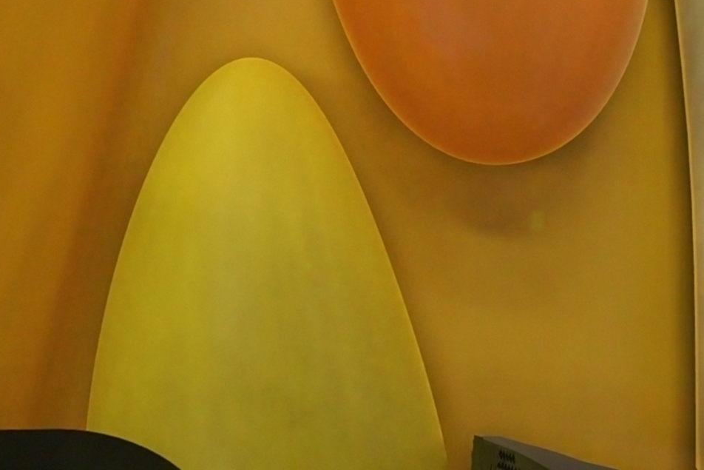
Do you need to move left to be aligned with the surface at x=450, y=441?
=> no
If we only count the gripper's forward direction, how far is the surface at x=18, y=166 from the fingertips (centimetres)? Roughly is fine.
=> 1 centimetre
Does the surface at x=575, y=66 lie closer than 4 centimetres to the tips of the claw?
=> no
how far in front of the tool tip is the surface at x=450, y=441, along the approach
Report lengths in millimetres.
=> 12 millimetres
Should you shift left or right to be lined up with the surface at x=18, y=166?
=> left
